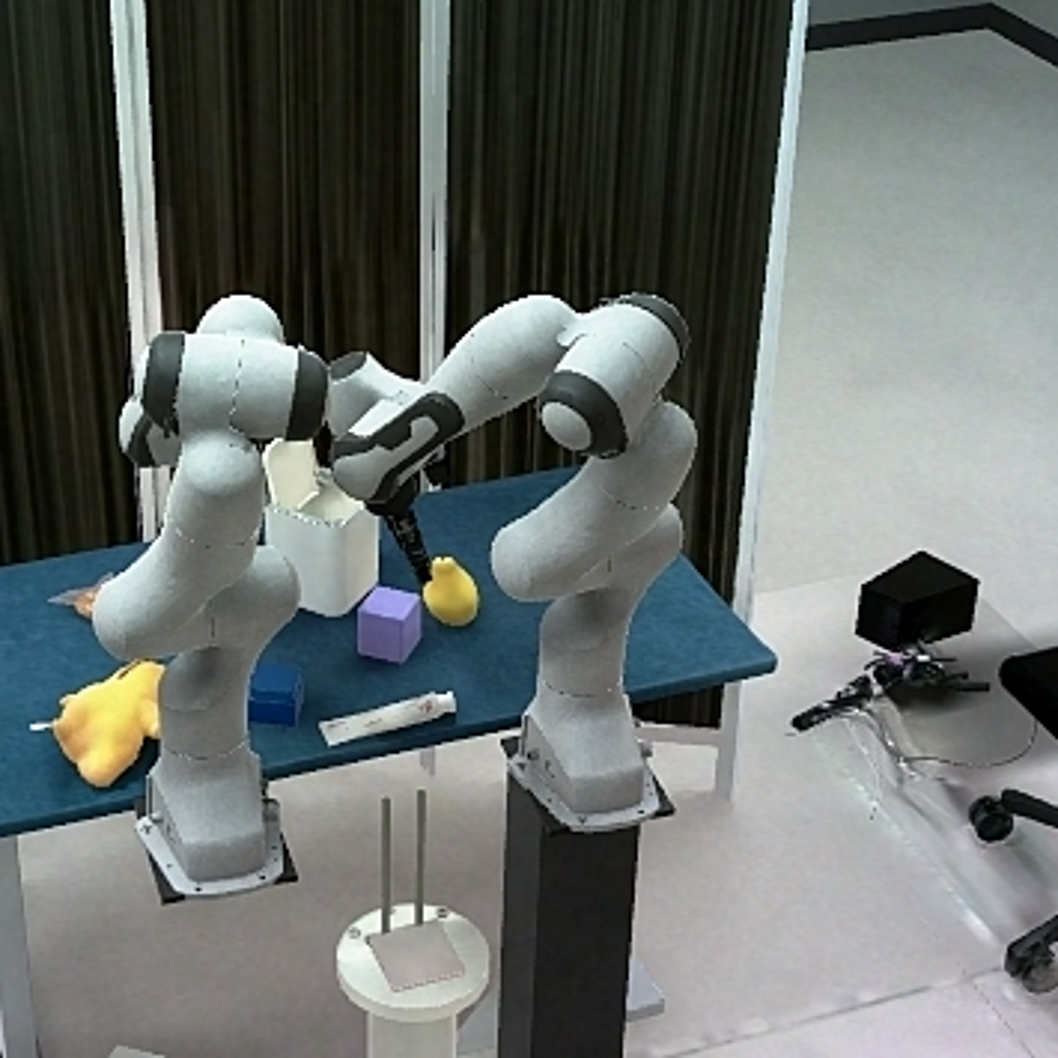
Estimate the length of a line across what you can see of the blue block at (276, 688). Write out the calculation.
True size ≈ 8.1 cm
Endpoints: (273, 723), (279, 664)
Size in pixels = sqrt((279 - 273)^2 + (723 - 664)^2) = 59 px
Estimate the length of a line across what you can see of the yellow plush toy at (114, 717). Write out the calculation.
True size ≈ 10.4 cm
Endpoints: (89, 686), (139, 747)
Size in pixels = sqrt((139 - 89)^2 + (747 - 686)^2) = 79 px
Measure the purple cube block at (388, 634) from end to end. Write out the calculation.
True size ≈ 10.6 cm
Endpoints: (388, 587), (388, 661)
Size in pixels = 661 - 587 = 74 px
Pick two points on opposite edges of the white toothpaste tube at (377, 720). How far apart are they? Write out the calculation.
True size ≈ 15.9 cm
Endpoints: (325, 734), (438, 704)
Size in pixels = sqrt((438 - 325)^2 + (734 - 704)^2) = 117 px
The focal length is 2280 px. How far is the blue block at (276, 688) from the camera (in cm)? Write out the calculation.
Depth = focal length * true size / size in pixels = 2280 * 8.1 / 59 = 313.0 cm
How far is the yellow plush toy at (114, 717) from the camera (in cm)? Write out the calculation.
Depth = focal length * true size / size in pixels = 2280 * 10.4 / 79 = 300.2 cm
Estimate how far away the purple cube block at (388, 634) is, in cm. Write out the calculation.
Depth = focal length * true size / size in pixels = 2280 * 10.6 / 74 = 326.6 cm
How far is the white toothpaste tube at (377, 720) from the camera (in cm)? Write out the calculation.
Depth = focal length * true size / size in pixels = 2280 * 15.9 / 117 = 309.8 cm
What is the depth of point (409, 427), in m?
2.77
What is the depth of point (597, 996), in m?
3.18
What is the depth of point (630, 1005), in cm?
362.7
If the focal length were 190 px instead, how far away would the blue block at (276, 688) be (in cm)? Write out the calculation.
Depth = focal length * true size / size in pixels = 190 * 8.1 / 59 = 26.1 cm
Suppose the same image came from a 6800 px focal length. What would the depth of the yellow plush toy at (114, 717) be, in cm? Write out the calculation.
Depth = focal length * true size / size in pixels = 6800 * 10.4 / 79 = 895.2 cm
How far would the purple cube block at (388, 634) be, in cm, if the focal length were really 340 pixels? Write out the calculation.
Depth = focal length * true size / size in pixels = 340 * 10.6 / 74 = 48.7 cm
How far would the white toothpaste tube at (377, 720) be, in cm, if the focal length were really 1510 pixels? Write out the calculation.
Depth = focal length * true size / size in pixels = 1510 * 15.9 / 117 = 205.2 cm
